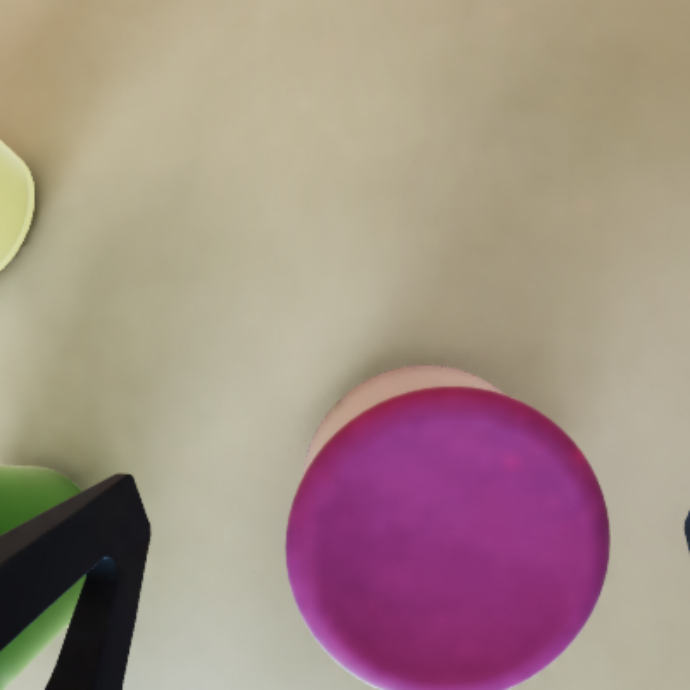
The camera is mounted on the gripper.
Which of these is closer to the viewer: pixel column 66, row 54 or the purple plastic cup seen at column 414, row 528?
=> It looks like the purple plastic cup seen at column 414, row 528 is nearer.
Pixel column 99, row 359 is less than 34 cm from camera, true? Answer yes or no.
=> Yes.
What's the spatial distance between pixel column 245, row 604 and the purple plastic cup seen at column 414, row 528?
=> My estimate is 10.9 cm.
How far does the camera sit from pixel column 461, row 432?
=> Somewhere near 8.7 cm.
